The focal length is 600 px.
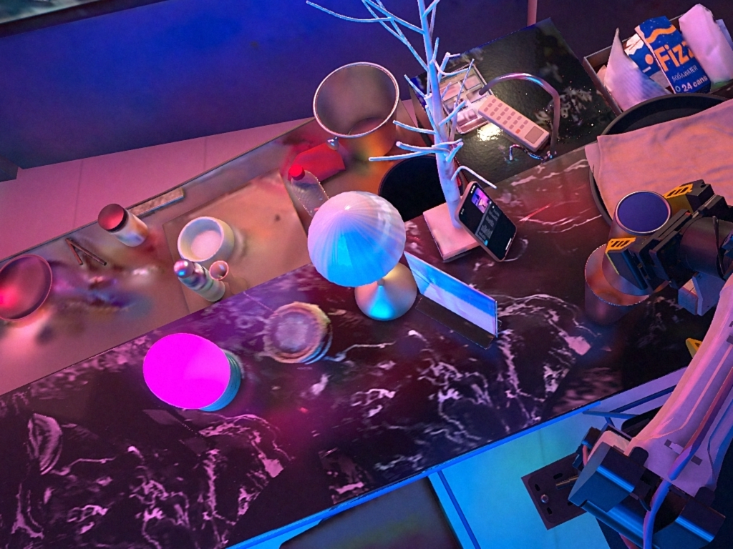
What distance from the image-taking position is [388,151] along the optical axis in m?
1.46

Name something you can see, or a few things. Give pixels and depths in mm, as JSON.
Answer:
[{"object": "white tree ornament", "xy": [446, 232], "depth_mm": 1065}, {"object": "silver tap", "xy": [543, 83], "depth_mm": 958}, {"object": "mushroom-shaped lamp", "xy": [358, 255], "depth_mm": 804}, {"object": "black phone", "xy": [490, 227], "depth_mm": 1008}, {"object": "silver ice bucket", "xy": [362, 124], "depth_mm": 1501}, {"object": "menu stand", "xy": [448, 294], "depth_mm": 938}]

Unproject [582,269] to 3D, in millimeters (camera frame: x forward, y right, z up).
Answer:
(1013, 362, 8)

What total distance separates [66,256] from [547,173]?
47.45 inches

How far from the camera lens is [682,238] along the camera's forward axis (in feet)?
2.05

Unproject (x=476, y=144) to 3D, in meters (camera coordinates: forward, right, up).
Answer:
(1.236, 0.225, 0.266)

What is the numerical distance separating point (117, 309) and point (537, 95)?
3.564ft

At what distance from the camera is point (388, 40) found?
2142mm

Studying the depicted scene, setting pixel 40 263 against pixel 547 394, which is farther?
pixel 40 263

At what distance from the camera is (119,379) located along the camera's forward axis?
1.13 metres

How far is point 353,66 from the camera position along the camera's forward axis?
4.495 ft

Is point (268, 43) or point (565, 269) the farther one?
point (268, 43)

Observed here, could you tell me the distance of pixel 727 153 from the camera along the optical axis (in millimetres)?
1021

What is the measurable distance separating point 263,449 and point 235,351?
0.604ft

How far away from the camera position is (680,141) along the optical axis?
104.6cm

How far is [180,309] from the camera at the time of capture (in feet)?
4.71

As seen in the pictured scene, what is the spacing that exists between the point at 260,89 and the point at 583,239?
5.482ft

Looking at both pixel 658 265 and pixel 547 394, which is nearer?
pixel 658 265
